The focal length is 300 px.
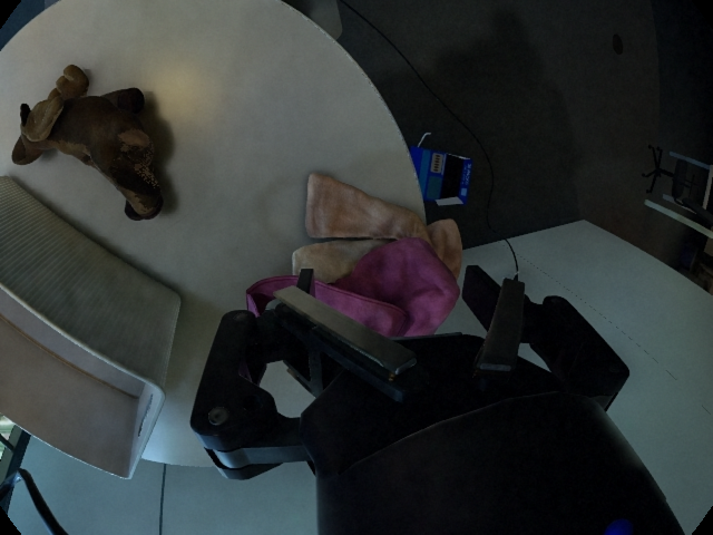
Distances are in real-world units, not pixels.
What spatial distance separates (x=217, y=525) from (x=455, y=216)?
1.843 meters

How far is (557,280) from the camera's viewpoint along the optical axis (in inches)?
55.09

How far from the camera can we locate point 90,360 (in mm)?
329

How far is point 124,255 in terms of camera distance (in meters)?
0.289

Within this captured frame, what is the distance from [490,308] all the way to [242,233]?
283 millimetres

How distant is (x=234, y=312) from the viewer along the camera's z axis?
108 mm

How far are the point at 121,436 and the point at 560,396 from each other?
553 millimetres

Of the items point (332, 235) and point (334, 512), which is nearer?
point (334, 512)

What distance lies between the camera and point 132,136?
0.198 m

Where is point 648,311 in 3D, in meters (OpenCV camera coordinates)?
(1.570, 0.236, 1.016)

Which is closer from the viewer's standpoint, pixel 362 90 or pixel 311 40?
pixel 311 40

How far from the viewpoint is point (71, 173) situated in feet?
0.726

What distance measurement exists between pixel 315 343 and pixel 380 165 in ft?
0.931

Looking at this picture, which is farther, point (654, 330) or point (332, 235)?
point (654, 330)

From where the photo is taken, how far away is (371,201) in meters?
0.345

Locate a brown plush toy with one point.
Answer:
(74, 123)

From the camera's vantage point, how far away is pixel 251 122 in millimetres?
271

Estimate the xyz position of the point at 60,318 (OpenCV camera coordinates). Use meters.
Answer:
(-0.259, 0.044, 0.163)
